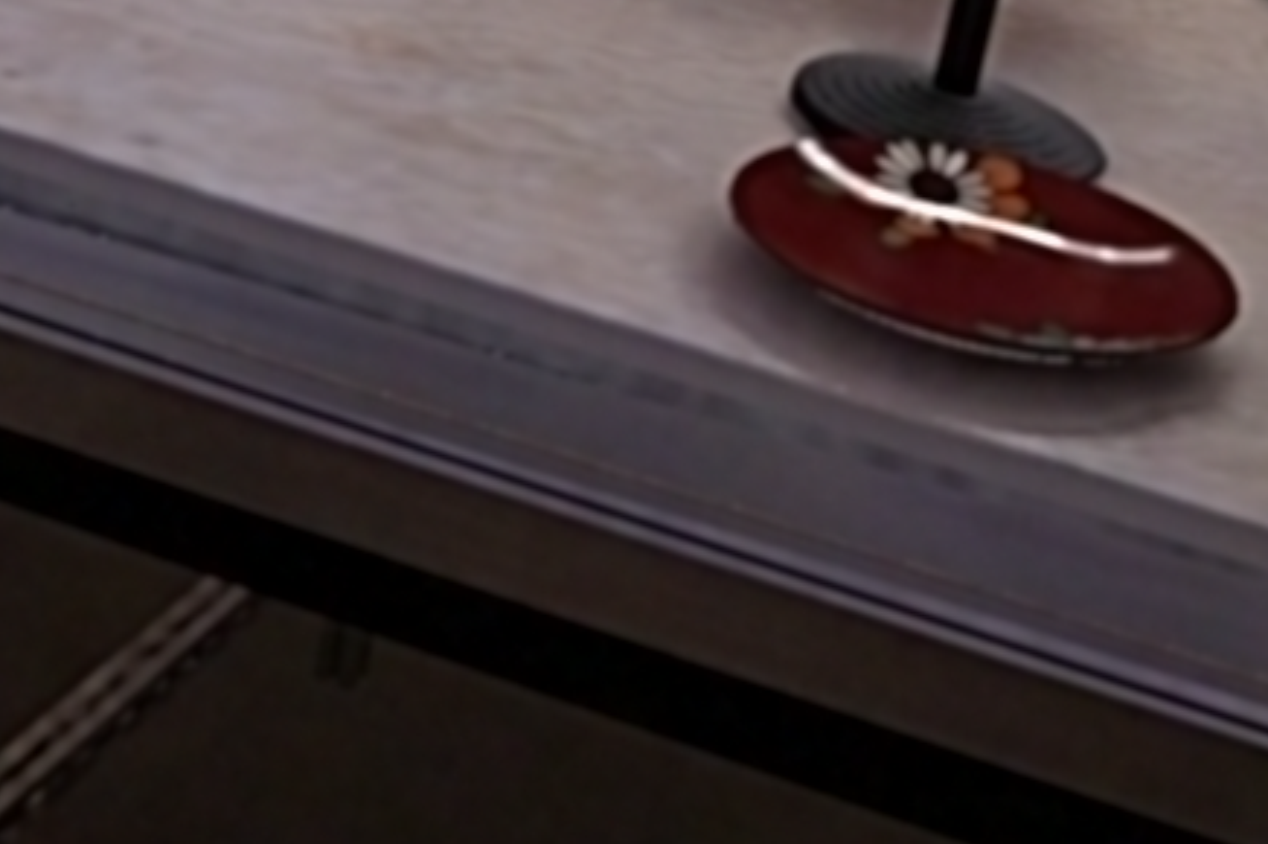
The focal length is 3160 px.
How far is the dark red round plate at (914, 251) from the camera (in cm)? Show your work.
True span ≈ 16.1 cm
Opposite edges: (727, 194), (1238, 308)
Span in the image = √((1238 - 727)² + (308 - 194)²) = 524 px
Distance from the camera = focal length · true span / span in the image = 3160 · 16.1 / 524 = 97.1 cm
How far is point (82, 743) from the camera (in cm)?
176.1
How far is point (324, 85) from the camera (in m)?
1.049
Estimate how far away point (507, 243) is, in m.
0.949
